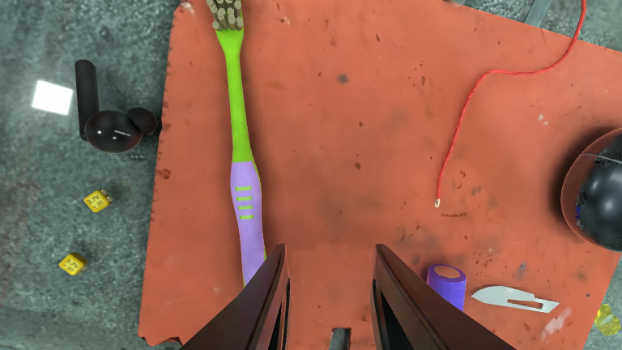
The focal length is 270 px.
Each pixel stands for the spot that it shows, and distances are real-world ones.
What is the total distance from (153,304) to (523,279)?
20.5 centimetres

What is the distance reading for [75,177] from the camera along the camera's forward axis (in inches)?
5.14

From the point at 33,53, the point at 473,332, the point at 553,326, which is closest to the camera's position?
the point at 473,332

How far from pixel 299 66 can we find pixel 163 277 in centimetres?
12.0

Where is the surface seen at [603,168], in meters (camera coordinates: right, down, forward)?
(0.137, -0.003, 0.125)

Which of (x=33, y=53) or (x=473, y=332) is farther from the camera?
(x=33, y=53)

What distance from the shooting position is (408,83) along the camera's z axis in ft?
0.419

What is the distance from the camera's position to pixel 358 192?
13.5 cm

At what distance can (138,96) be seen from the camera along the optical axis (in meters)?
0.127

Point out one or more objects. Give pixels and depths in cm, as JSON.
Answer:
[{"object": "scalpel blade", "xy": [483, 296], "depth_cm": 15.3}, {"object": "black wireless earbud", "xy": [102, 127], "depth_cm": 10.7}, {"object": "small yellow battery", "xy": [76, 264], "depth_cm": 12.7}, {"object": "thin red wire", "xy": [569, 48], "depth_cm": 13.3}]

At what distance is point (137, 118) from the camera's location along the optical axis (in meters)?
0.111

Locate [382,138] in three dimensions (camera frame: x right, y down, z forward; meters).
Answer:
(0.035, -0.018, 0.131)

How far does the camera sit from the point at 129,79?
4.94 inches

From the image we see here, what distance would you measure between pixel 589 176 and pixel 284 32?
0.159 metres

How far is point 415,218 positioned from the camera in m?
0.141

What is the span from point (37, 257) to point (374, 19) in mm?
202

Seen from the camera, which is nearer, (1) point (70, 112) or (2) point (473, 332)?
(2) point (473, 332)

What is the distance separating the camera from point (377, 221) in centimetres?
13.9
